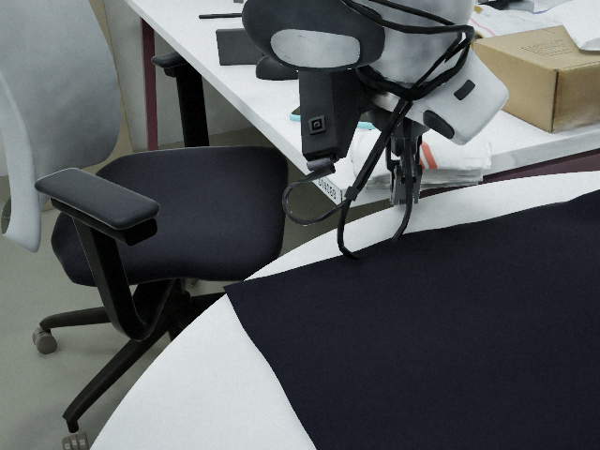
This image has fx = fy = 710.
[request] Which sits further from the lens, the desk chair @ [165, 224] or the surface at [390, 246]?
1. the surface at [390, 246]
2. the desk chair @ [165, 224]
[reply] 2
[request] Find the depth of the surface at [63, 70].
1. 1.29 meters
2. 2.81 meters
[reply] 1
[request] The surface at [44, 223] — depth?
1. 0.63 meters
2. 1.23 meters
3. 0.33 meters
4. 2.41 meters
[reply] 4
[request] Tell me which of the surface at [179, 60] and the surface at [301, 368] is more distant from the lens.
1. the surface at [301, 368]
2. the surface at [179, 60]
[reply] 2
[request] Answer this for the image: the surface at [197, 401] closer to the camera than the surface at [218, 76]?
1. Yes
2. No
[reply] 1
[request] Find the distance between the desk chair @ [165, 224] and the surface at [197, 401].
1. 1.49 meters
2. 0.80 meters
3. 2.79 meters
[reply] 2
